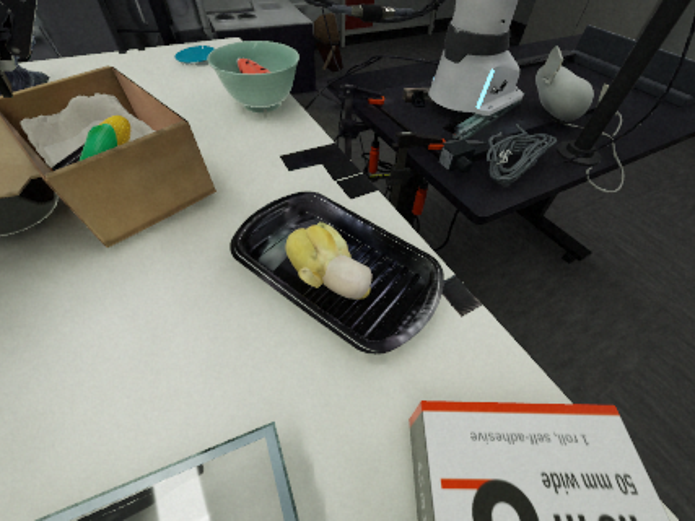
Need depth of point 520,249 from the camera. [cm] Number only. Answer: 149.0
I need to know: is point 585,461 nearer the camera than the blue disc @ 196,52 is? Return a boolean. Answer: true
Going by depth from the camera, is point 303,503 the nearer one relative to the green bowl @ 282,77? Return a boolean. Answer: true
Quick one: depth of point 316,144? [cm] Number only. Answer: 59.5
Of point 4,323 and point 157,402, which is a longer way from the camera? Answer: point 4,323
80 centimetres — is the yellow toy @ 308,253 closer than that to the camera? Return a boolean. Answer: true
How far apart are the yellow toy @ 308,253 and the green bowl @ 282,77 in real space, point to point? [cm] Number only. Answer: 40.2
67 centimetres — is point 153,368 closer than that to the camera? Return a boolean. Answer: true
